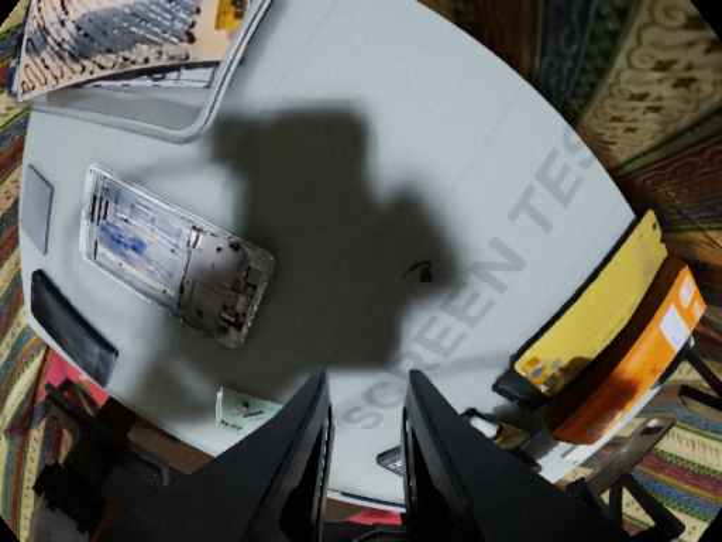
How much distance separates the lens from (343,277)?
153mm

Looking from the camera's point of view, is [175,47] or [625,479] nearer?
[175,47]

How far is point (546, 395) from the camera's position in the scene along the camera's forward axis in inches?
7.47

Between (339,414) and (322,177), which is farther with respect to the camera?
(339,414)

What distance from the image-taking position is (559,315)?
6.49 inches

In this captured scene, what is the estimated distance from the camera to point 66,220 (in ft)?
0.444

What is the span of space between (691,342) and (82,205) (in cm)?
58.1

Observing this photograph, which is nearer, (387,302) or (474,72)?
(474,72)

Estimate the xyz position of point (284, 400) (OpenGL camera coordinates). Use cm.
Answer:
(-5.3, -9.0, -19.1)

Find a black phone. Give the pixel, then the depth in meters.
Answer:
(48, 297), 0.147 meters

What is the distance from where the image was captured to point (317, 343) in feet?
0.558

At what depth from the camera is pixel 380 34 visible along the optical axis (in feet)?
0.344

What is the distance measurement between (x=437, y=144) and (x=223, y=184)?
0.104 m

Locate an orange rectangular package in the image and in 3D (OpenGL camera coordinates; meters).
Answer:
(643, 353), at (0.206, -0.060, -0.144)

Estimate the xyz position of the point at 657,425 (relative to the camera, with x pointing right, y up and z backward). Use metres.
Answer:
(0.187, -0.097, -0.103)

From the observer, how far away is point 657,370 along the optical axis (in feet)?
0.482

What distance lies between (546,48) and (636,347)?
202 millimetres

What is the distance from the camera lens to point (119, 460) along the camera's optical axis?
0.251 m

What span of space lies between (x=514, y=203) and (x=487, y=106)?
0.166 feet
